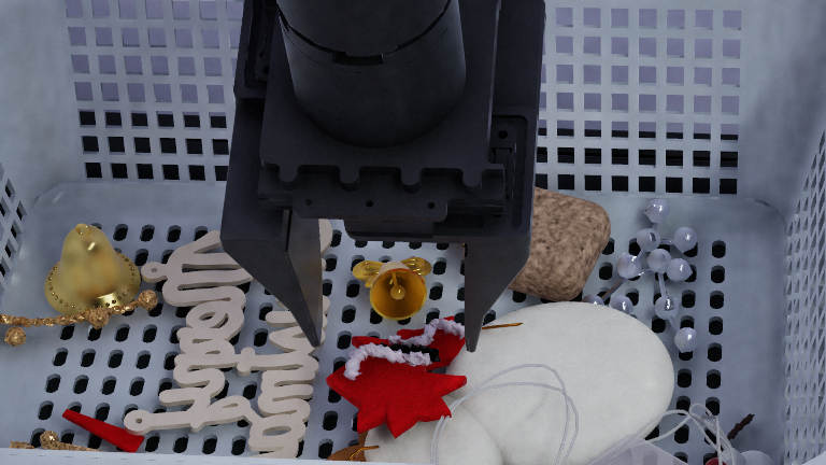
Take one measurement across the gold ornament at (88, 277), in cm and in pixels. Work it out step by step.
Actual span ≈ 3.1 cm
Edges: (57, 309), (115, 251)
Span in the image = sqrt((115 - 57)^2 + (309 - 251)^2) = 82 px
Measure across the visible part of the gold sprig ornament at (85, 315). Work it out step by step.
Actual span ≈ 5.0 cm
Edges: (24, 326), (156, 303)
Span in the image = sqrt((156 - 24)^2 + (326 - 303)^2) = 134 px
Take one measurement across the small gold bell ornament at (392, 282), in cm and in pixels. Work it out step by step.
Actual span ≈ 2.2 cm
Edges: (391, 260), (395, 319)
Span in the image = sqrt((395 - 391)^2 + (319 - 260)^2) = 59 px
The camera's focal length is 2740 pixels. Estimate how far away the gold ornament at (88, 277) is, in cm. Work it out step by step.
Depth = focal length * actual span / span in the image = 2740 * 3.1 / 82 = 103.6 cm
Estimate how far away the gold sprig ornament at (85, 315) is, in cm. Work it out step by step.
Depth = focal length * actual span / span in the image = 2740 * 5.0 / 134 = 102.2 cm
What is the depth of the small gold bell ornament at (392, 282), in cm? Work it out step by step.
Depth = focal length * actual span / span in the image = 2740 * 2.2 / 59 = 102.2 cm
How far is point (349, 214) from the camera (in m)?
0.88
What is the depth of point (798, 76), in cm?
100.7
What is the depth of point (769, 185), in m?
1.04
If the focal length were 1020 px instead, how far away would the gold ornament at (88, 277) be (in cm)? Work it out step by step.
Depth = focal length * actual span / span in the image = 1020 * 3.1 / 82 = 38.6 cm
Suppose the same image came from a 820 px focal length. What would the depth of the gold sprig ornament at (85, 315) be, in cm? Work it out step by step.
Depth = focal length * actual span / span in the image = 820 * 5.0 / 134 = 30.6 cm
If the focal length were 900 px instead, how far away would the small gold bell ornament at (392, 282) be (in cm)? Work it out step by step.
Depth = focal length * actual span / span in the image = 900 * 2.2 / 59 = 33.6 cm
